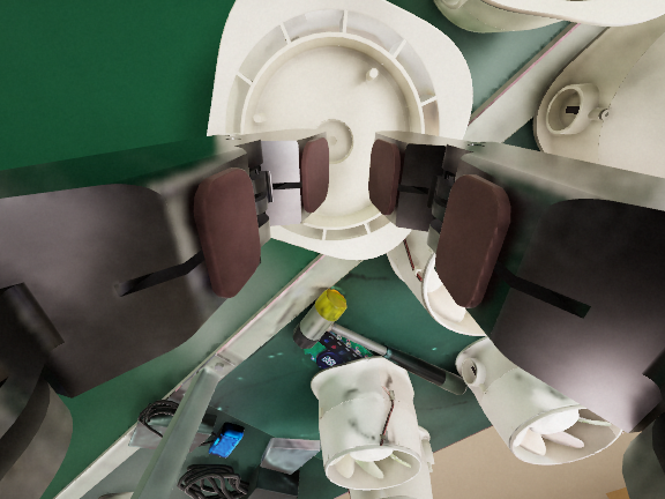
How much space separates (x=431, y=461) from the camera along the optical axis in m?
0.42

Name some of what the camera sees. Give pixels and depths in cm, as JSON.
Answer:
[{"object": "blue battery pack", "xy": [231, 432], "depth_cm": 43.3}, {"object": "hammer", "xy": [323, 324], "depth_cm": 30.0}, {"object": "white housing", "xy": [370, 432], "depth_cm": 29.5}]

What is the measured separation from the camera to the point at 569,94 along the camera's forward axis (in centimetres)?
20.8

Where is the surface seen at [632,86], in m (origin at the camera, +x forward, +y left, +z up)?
(0.170, -0.190, 0.103)

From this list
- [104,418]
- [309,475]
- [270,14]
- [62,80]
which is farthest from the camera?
[309,475]

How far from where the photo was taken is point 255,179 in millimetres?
89

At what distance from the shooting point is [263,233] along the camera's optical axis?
9.9 centimetres

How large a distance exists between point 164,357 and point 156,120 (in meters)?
0.32

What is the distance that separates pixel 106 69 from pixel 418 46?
24.9 centimetres

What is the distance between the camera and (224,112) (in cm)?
15.0

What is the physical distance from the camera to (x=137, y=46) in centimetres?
21.5

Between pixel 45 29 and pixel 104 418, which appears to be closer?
pixel 45 29

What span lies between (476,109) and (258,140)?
0.23m

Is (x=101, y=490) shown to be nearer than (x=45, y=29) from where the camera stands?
No

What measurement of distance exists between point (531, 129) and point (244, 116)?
243mm

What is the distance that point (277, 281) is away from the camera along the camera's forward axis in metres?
0.32

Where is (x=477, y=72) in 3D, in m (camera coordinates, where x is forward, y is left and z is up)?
(0.224, -0.121, 0.148)

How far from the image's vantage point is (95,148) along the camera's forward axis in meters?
0.25
